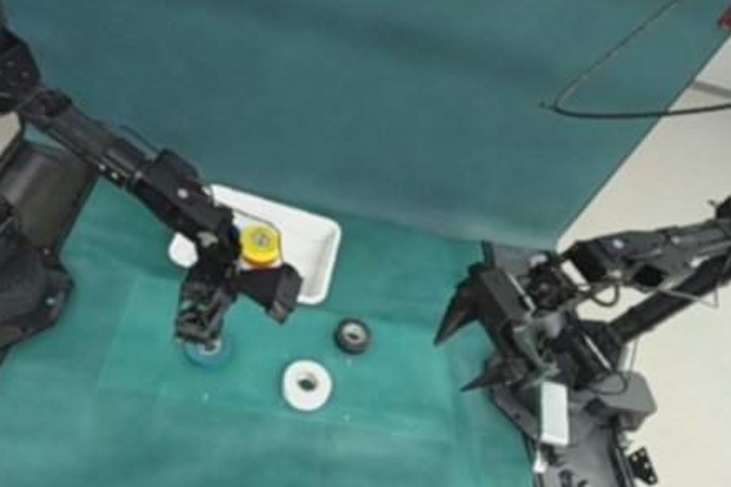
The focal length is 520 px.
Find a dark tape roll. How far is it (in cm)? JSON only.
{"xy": [347, 324], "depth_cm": 92.2}
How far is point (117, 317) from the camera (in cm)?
85.1
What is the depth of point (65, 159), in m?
1.086
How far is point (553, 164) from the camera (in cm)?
105.8
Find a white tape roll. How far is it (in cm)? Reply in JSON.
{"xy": [315, 371], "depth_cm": 84.7}
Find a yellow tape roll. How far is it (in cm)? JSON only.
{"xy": [257, 256], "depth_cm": 97.6}
